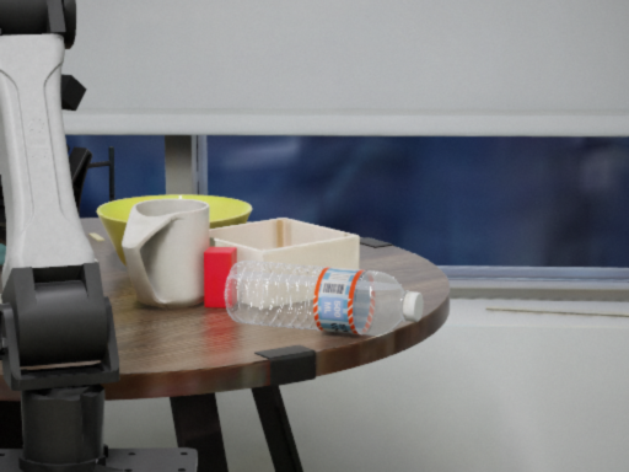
For this image, determine the depth of the plastic water bottle @ (307, 309). Measure in feet. Leave out the unit.
=> 6.4
How far off is the white mug @ (173, 243) from whoever took this picture in feet? Leave out the unit.
=> 6.8
Compute the depth of the black stand @ (97, 165) in camera coordinates. Measure in feet. Leave out the unit.
=> 7.9
